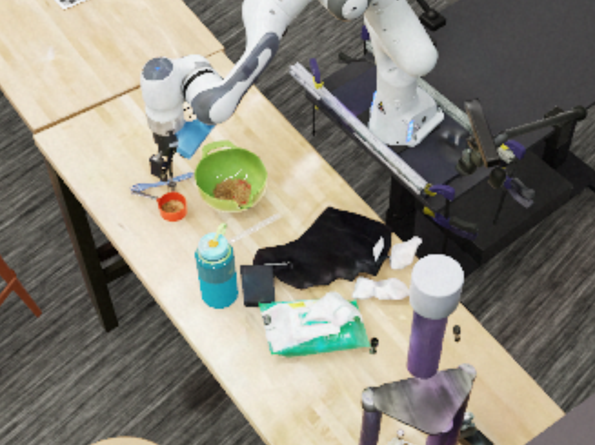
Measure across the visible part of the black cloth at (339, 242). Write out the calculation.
Real size ≈ 36.8 cm
Endpoints: (252, 259), (392, 233)
Apparent size = √((392 - 252)² + (259 - 233)²) = 142 px
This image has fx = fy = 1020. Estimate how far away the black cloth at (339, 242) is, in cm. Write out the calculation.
Distance = focal length · real size / apparent size = 1020 · 36.8 / 142 = 264.3 cm
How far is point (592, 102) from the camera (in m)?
3.083
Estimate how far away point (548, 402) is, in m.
2.429
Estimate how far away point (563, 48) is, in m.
3.210
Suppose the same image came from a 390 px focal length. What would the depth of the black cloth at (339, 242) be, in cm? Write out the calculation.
Distance = focal length · real size / apparent size = 390 · 36.8 / 142 = 101.1 cm
